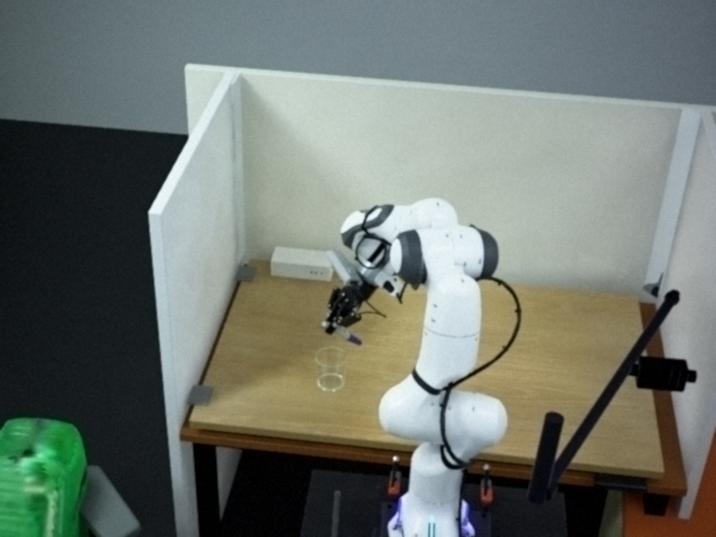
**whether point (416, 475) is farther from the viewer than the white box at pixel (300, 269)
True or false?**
False

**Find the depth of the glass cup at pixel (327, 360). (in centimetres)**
286

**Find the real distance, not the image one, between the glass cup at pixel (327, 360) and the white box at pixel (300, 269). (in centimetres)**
45

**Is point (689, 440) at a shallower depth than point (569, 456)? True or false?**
False

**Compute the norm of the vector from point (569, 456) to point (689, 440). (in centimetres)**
76

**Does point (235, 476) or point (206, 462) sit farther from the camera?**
point (235, 476)

